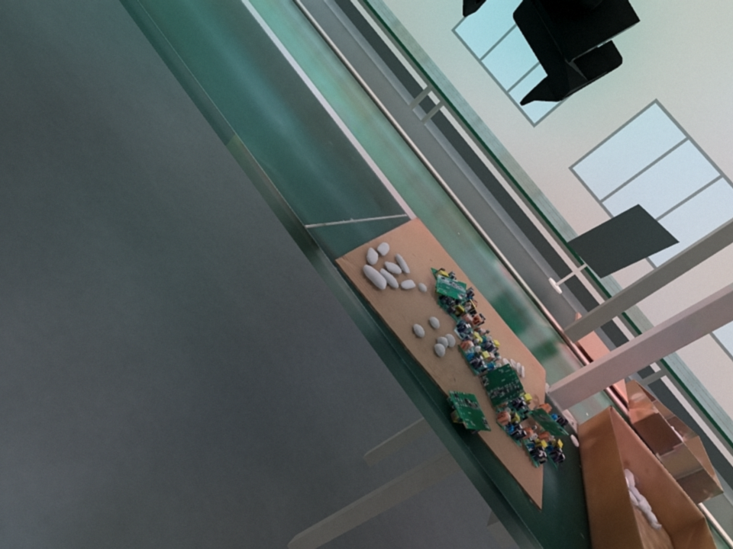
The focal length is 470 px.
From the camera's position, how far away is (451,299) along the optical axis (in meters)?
0.698

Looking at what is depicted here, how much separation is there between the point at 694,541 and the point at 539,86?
0.817m

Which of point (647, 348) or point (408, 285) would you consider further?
point (647, 348)

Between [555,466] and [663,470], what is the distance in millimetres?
291

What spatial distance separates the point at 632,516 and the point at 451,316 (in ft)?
1.083

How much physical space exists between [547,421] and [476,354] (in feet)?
0.448

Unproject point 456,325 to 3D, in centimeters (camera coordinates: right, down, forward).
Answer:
(13.6, 7.6, 70.1)

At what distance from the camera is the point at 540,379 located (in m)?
0.824

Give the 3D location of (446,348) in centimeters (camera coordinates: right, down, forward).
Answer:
(10.8, 9.9, 62.5)

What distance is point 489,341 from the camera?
71.5cm

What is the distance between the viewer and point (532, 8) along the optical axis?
316 millimetres

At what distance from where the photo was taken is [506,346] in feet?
2.637

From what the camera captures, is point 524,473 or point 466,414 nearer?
point 466,414

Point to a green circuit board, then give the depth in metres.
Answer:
[511,428], 0.596 metres

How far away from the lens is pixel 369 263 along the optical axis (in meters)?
0.614

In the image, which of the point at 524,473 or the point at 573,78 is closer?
the point at 573,78

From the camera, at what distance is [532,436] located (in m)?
0.629

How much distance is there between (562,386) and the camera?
31.30 inches

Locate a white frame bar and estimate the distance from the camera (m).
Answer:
(639, 351), 0.736 m
